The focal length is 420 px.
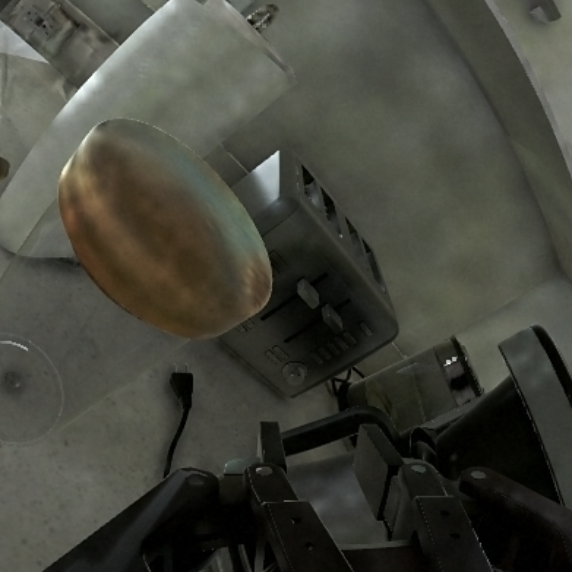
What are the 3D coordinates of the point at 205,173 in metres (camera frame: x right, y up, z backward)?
(-0.045, 0.065, -0.231)

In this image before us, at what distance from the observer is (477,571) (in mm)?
61

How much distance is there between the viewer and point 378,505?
0.121 meters

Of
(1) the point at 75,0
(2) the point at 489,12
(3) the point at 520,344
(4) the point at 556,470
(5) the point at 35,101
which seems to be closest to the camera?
(4) the point at 556,470

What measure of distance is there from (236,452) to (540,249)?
748mm

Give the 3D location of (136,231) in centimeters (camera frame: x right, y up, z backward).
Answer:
(-5.4, 2.1, -14.5)

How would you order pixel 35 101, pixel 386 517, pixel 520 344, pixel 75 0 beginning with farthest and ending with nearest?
pixel 75 0, pixel 35 101, pixel 520 344, pixel 386 517

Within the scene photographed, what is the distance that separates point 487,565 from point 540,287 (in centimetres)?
94.1

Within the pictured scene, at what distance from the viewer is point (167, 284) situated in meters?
0.150

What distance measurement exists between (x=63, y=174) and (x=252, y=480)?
0.145 meters

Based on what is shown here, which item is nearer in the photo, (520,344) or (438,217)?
(520,344)

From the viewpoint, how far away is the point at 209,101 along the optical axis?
0.316 m

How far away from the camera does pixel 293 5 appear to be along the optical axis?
572mm

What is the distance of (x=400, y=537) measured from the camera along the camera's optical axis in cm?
9.6

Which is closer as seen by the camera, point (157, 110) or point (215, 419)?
point (157, 110)

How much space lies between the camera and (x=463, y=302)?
2.861 feet

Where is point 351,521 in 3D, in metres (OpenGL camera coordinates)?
(0.054, -0.176, -0.280)

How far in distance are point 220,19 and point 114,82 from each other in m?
0.099

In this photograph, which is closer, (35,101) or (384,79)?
(35,101)

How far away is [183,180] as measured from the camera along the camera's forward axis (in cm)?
20.2

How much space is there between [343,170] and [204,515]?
2.285 ft

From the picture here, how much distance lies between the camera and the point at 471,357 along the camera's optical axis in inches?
33.20

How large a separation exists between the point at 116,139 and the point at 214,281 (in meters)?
0.079
